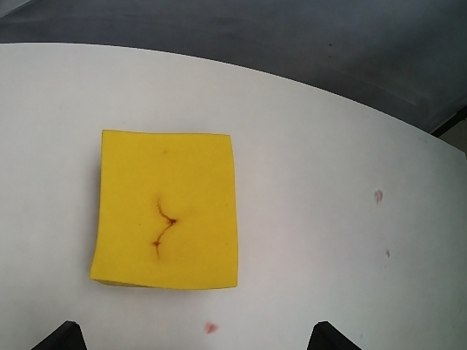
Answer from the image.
The yellow sponge — how wide is it in reality? (Unit: cm) Reply in plain English.

The width across the yellow sponge works out to 9.7 cm.

